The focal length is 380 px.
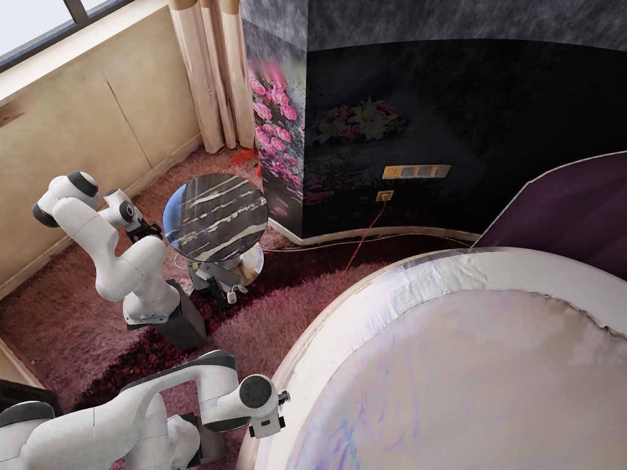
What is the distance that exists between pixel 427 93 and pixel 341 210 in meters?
0.812

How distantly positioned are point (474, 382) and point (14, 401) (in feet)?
5.973

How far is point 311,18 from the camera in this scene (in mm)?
1120

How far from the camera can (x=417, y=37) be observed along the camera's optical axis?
1.251m

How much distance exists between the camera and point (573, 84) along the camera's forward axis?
1410mm

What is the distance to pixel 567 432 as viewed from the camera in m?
1.394

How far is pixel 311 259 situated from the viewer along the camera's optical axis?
229.6 cm

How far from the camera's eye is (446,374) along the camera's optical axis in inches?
58.06

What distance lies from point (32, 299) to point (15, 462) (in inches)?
66.99

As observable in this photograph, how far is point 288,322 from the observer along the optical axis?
2103mm

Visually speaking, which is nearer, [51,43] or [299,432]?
[299,432]

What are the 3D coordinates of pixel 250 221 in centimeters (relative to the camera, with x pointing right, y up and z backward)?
(-29.7, 6.2, -181.1)

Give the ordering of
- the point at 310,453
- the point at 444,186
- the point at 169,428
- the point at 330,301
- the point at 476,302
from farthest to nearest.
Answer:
the point at 330,301
the point at 444,186
the point at 476,302
the point at 310,453
the point at 169,428

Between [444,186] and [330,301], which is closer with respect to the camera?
[444,186]

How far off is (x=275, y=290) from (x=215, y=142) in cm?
110.6

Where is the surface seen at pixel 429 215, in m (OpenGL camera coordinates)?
(0.683, 0.113, -2.251)

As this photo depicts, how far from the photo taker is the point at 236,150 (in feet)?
8.786
